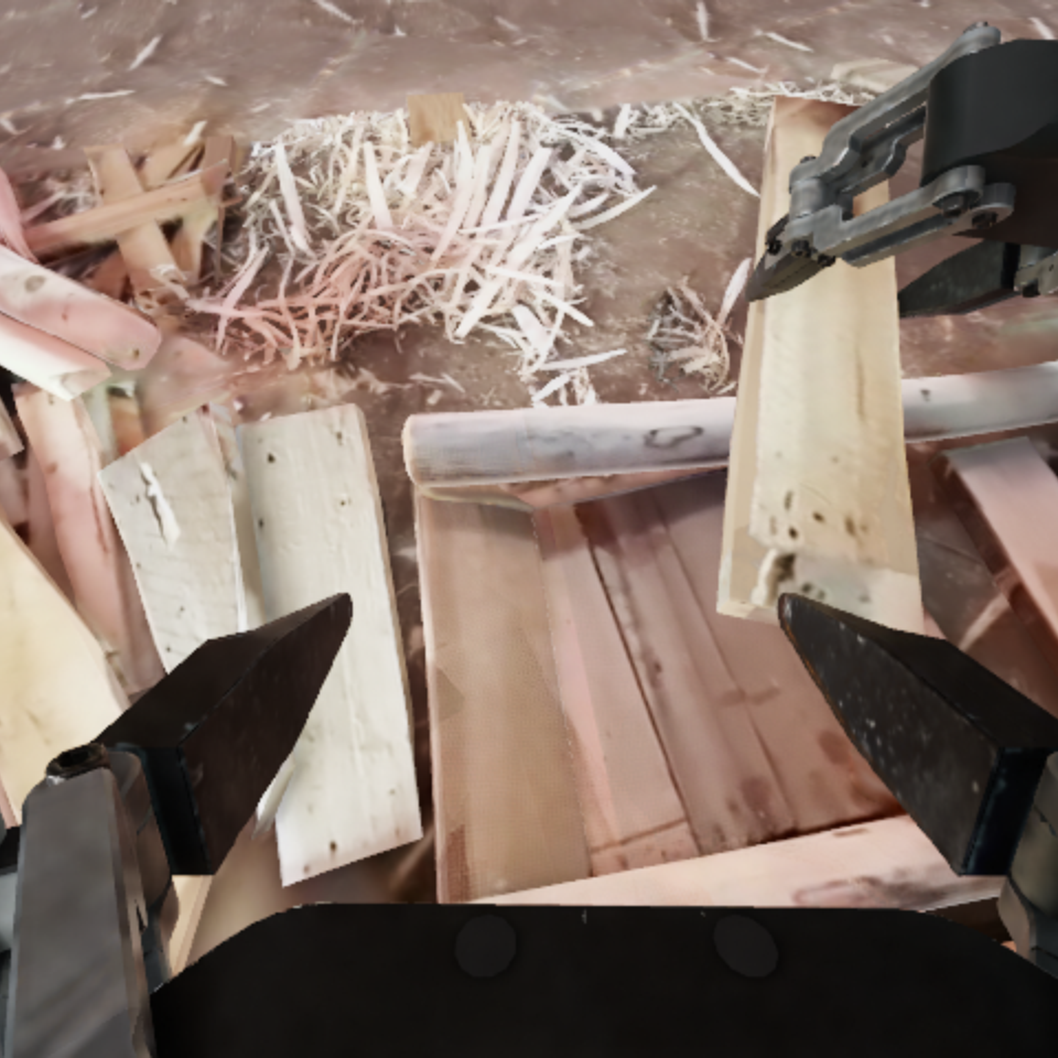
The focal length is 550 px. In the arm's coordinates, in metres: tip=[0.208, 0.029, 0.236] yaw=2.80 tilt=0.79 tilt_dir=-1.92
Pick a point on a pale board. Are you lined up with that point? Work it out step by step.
Pale board: pixel (369, 812)
Where the gripper would land if it went straight down: (549, 709)
Error right in the picture ≈ -0.093 m
Error up in the picture ≈ -0.050 m
Picture right, in the arm's axes = (cos(yaw), sin(yaw)) = (cos(2.80), sin(2.80)) = (-0.942, 0.335)
Picture up, in the arm's axes = (-sin(yaw), cos(yaw)) = (-0.335, -0.942)
Move = error right × picture right + error up × picture up = -0.093 × (-0.942, 0.335) + (-0.050) × (-0.335, -0.942) = (0.104, 0.016) m
Goal = tip + move = (0.208, 0.029) + (0.104, 0.016) = (0.312, 0.045) m
Distance to move = √(0.104² + 0.016²) = 0.105 m
Lined up (within 0.02 m)? 0.105 ≥ 0.02, so no
